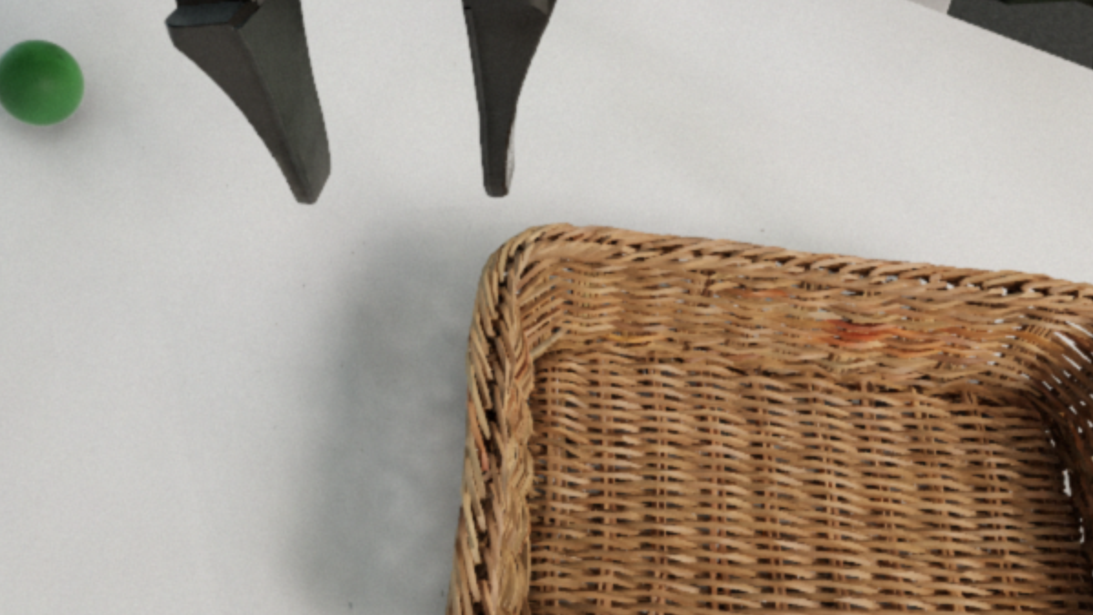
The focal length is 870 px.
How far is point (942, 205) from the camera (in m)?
0.478
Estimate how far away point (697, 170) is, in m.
0.479
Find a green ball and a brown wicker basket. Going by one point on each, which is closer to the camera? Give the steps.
Green ball: at (44, 73), depth: about 43.3 cm
Brown wicker basket: at (493, 570), depth: about 28.9 cm
Comparison: 28.9 < 43.3
Closer: brown wicker basket
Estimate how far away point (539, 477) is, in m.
0.380
